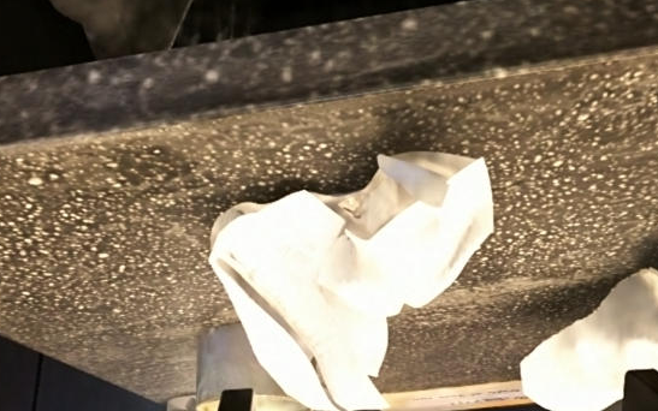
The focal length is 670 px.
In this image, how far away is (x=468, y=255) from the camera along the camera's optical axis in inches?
8.70

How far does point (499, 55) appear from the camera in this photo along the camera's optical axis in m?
0.222

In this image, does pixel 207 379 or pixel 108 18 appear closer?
pixel 207 379

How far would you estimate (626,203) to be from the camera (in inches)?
12.03

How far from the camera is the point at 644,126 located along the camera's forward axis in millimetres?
249

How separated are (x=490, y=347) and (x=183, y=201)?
0.325 metres

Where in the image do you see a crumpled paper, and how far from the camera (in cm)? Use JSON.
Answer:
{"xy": [298, 302], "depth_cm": 27.0}

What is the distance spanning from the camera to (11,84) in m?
0.258

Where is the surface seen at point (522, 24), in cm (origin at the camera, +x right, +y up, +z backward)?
(6.6, 6.1, -22.5)

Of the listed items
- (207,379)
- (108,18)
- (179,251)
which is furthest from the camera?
(108,18)

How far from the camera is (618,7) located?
221mm

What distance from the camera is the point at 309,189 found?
280 millimetres

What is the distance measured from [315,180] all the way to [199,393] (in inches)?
8.54

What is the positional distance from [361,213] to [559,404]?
225 mm

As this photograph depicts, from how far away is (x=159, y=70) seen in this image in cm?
24.7

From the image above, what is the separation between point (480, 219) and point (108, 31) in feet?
1.105

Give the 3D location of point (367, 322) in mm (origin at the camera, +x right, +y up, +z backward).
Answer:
(18, -53, -297)
